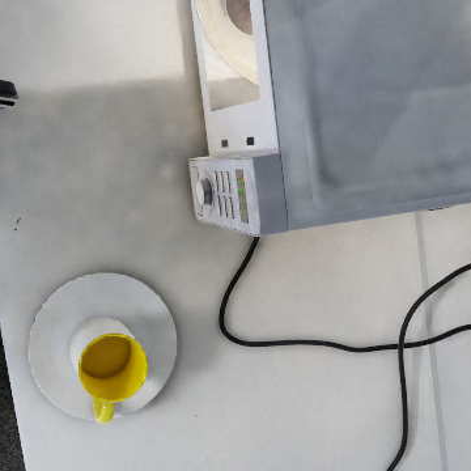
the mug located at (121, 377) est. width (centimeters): 8.5
